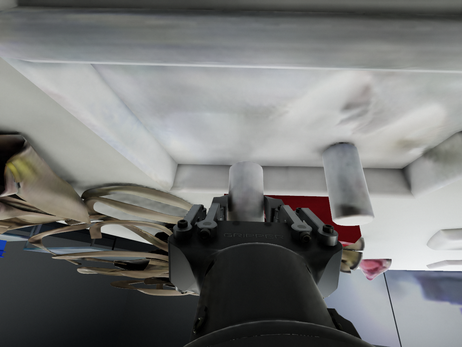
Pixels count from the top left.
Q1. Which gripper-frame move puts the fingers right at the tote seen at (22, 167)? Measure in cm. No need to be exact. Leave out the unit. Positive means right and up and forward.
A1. (-25, 3, 1)

